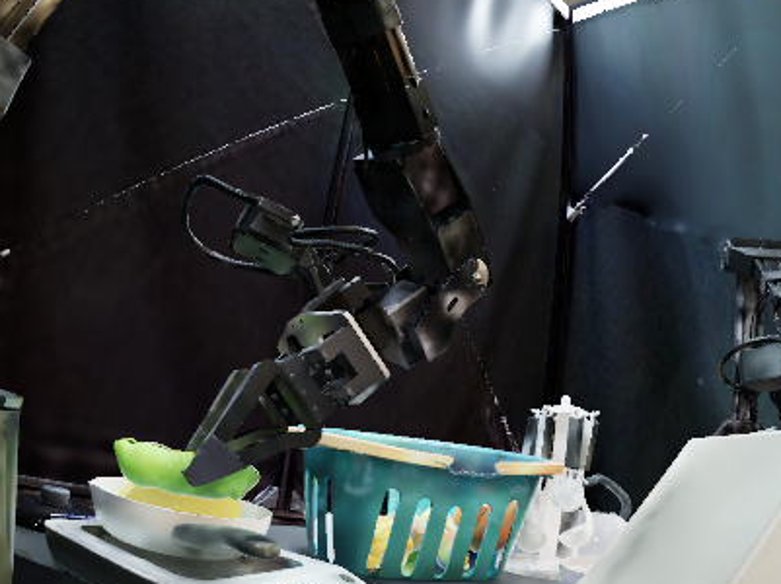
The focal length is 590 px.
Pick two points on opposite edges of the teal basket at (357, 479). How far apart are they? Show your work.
Actual size ≈ 21.3 cm
Edges: (303, 498), (523, 524)
Size in pixels = √((523 - 303)² + (524 - 498)²) = 222 px
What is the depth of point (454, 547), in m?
0.51
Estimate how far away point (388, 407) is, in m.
0.89
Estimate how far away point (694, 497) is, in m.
0.13
